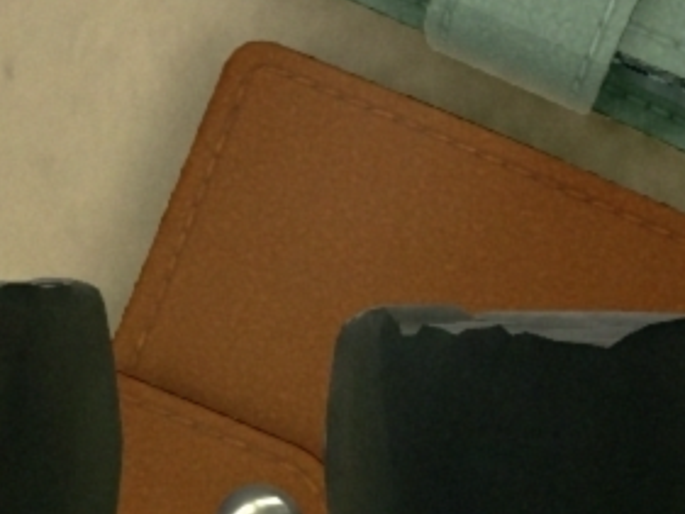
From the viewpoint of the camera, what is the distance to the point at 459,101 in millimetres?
234

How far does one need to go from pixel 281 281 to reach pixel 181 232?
1.4 cm

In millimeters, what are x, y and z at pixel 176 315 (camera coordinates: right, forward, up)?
(-20, 217, -7)

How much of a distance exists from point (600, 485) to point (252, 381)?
170 mm

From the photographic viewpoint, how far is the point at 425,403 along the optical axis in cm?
7.3

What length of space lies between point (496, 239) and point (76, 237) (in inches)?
2.29

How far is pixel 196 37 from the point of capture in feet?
0.778

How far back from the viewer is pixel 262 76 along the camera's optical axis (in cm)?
21.6

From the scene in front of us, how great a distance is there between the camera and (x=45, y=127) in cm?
23.8

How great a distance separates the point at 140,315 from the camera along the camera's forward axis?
218 millimetres

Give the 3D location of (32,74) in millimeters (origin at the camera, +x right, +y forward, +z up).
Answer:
(-41, 239, 24)

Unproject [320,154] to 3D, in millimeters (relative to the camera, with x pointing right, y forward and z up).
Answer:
(-3, 214, 12)

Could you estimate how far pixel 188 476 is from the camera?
213 millimetres

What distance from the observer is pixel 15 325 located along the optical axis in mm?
78

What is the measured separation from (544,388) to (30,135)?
0.193m

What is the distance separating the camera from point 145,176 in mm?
237
